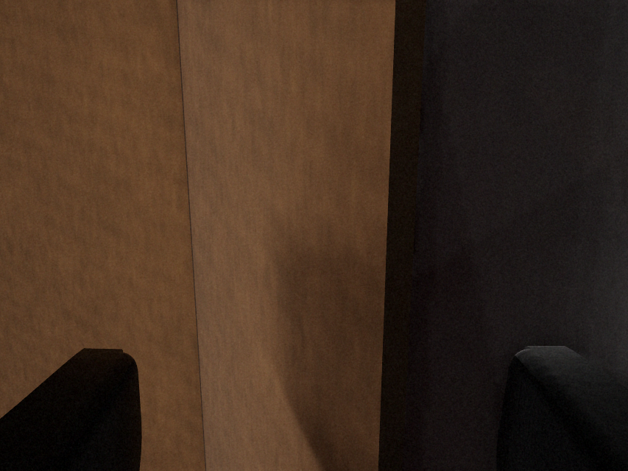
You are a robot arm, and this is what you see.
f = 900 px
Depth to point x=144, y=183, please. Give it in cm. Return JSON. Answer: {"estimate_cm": 15.4}
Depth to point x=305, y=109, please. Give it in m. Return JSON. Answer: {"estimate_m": 0.087}
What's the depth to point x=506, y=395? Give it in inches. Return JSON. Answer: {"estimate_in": 3.6}
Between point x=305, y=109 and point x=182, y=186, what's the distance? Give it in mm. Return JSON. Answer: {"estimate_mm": 63}
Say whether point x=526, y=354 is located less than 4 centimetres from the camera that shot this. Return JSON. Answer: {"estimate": false}
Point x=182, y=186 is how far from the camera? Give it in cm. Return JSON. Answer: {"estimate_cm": 14.7}
